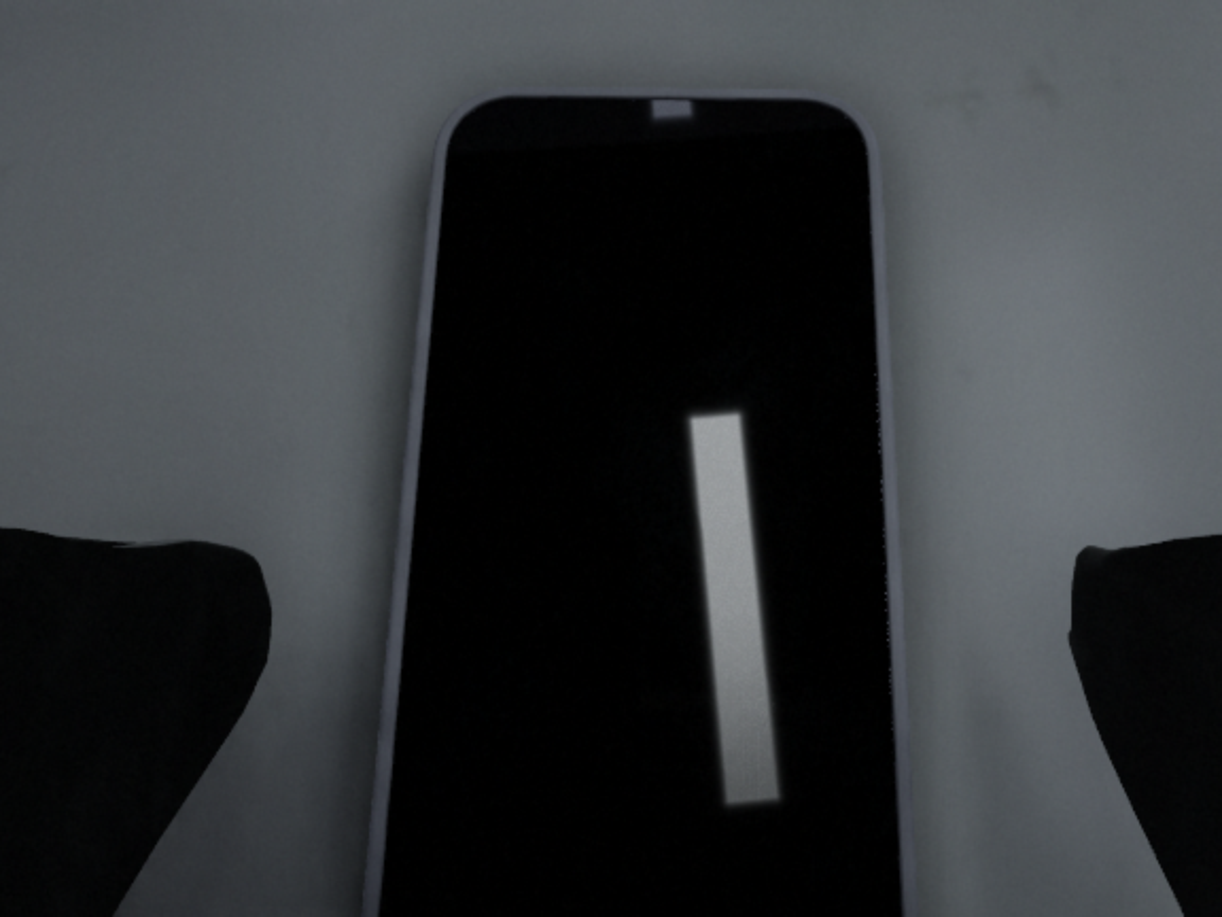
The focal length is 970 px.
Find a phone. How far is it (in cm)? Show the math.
Position in the image: (646, 347)
Endpoints: (400, 502), (896, 502)
Size in pixels = 896 - 400 = 496 px
Actual size ≈ 7.4 cm
Distance = focal length · actual size / size in pixels = 970 · 7.4 / 496 = 14.5 cm
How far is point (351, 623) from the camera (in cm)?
15.0
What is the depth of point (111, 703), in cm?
8.3
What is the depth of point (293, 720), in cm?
14.6
